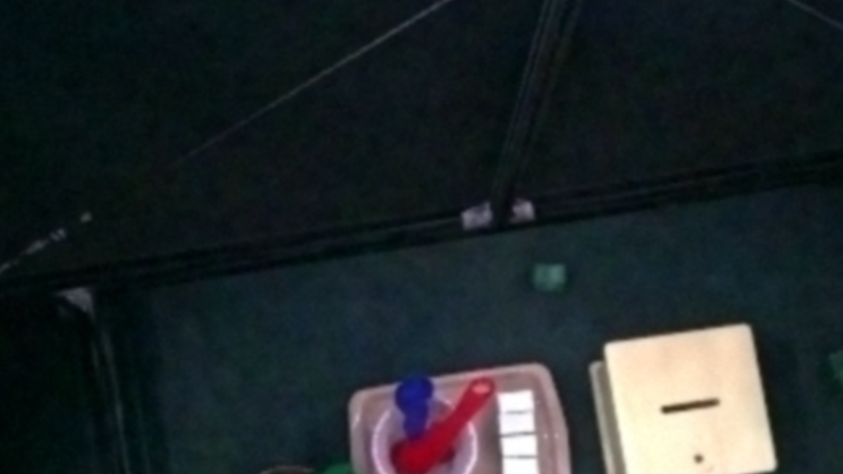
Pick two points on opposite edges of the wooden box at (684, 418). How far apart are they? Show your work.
Physical size ≈ 17.9 cm
Endpoints: (600, 434), (763, 405)
Size in the image = √((763 - 600)² + (434 - 405)²) = 166 px
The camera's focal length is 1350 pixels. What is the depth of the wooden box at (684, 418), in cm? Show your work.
Depth = focal length × physical size / size in the image = 1350 × 17.9 / 166 = 145.6 cm
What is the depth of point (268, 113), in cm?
110.0
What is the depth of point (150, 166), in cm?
116.7
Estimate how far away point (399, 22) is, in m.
0.977
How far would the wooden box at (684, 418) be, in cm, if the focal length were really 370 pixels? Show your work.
Depth = focal length × physical size / size in the image = 370 × 17.9 / 166 = 39.9 cm
